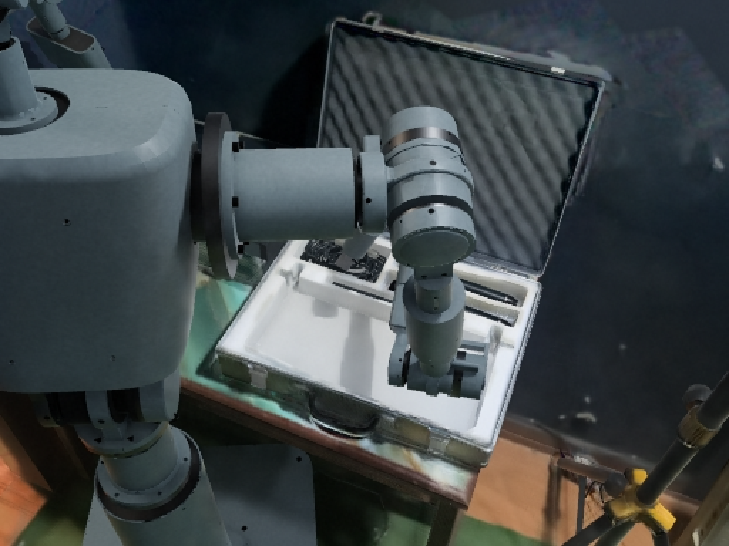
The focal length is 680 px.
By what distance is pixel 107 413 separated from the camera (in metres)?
0.814

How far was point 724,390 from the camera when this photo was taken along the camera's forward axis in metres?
1.014

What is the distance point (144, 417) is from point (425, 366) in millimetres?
377

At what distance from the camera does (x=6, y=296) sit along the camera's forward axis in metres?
0.636

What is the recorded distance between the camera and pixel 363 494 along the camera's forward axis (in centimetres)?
187.0

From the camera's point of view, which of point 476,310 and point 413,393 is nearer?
point 413,393

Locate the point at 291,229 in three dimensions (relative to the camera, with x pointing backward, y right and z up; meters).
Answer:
(-0.668, -0.072, 0.043)

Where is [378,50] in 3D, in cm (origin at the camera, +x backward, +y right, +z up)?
(-129.9, 2.6, 42.7)

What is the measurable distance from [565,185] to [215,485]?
3.331 ft

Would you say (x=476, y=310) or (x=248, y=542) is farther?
(x=248, y=542)

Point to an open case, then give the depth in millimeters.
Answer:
(526,130), 1263 millimeters

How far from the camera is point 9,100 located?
0.584 metres

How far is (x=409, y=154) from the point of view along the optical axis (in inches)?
26.90

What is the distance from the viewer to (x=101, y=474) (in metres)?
1.004

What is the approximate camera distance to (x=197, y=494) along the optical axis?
104.3 centimetres

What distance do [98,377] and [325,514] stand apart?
1.257 m

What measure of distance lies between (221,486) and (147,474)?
0.639 m

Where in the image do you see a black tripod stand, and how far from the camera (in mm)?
[634,504], 1304 mm

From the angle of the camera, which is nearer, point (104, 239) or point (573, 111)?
point (104, 239)
